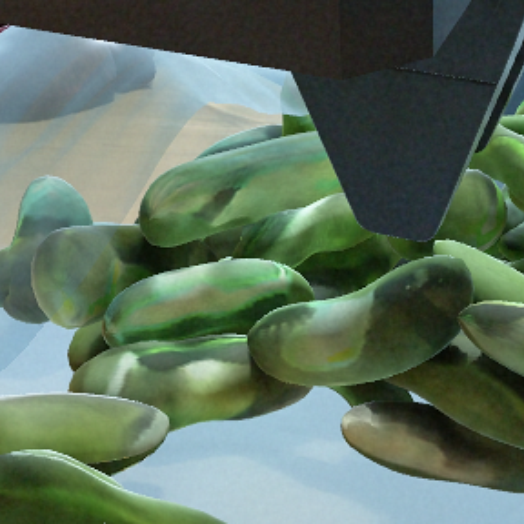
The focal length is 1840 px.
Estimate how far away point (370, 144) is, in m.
0.24
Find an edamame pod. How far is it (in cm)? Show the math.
Pixel: (423, 295)
Edge pixels: (260, 368), (472, 293)
Size in the image = sqrt((472 - 260)^2 + (368 - 293)^2) = 225 px
True size ≈ 3.6 cm
Depth = focal length * true size / size in the image = 1840 * 3.6 / 225 = 29.4 cm
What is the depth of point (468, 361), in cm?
27.5
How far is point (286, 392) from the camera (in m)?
0.29
